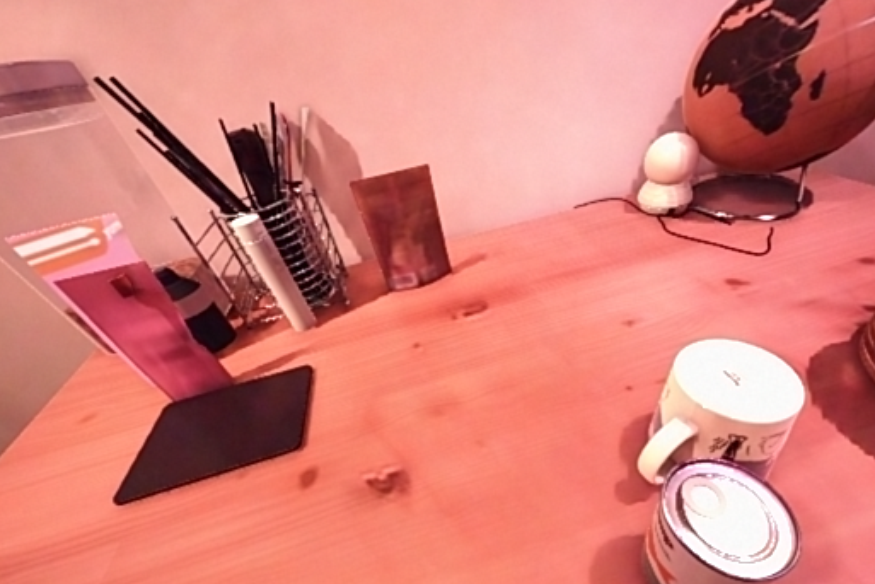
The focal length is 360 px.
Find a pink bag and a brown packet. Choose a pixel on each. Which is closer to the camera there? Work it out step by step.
Pink bag: at (133, 296), depth ≈ 33.3 cm
Brown packet: at (411, 265), depth ≈ 50.1 cm
Compare the depths: 33.3 < 50.1
Closer: pink bag
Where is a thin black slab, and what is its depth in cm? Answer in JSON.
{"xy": [222, 424], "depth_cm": 36.2}
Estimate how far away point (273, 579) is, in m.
0.251
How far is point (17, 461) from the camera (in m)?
0.370
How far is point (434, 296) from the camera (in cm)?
50.3
